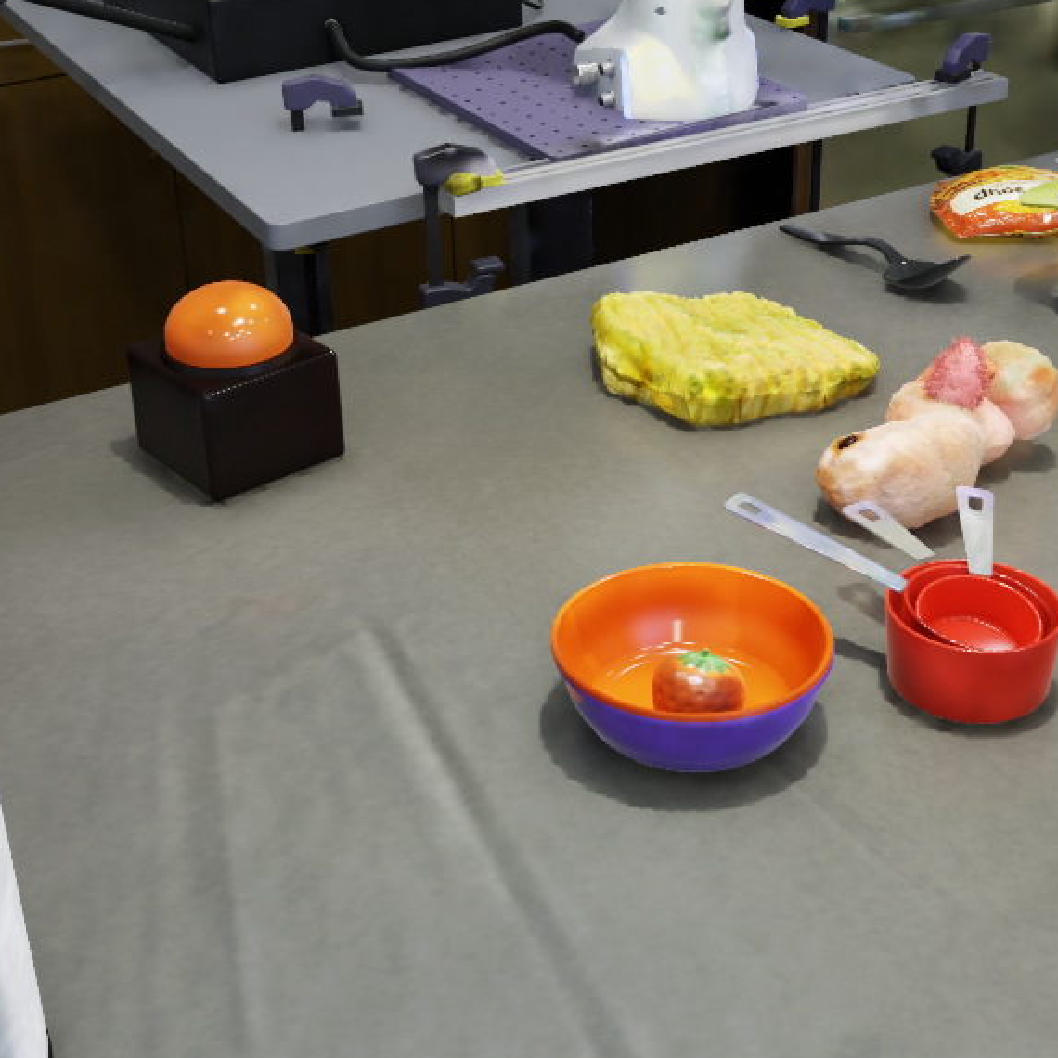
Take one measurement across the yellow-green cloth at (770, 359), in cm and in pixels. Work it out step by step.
Real size: about 19.5 cm
Edge pixels: (595, 359), (877, 359)
Apparent size = 877 - 595 = 282 px
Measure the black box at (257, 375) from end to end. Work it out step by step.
Real size: about 14.2 cm
Edge pixels: (135, 423), (330, 348)
Apparent size = sqrt((330 - 135)^2 + (423 - 348)^2) = 209 px
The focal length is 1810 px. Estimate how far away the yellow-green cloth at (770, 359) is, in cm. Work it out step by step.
Depth = focal length * real size / apparent size = 1810 * 19.5 / 282 = 125.2 cm
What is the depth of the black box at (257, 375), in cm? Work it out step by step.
Depth = focal length * real size / apparent size = 1810 * 14.2 / 209 = 123.0 cm
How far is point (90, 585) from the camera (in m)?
1.057
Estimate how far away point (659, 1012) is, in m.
0.741
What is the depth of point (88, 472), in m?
1.186
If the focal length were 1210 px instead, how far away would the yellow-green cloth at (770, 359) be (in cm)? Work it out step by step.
Depth = focal length * real size / apparent size = 1210 * 19.5 / 282 = 83.7 cm
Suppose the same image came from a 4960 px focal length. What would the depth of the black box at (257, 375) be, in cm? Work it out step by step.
Depth = focal length * real size / apparent size = 4960 * 14.2 / 209 = 337.0 cm
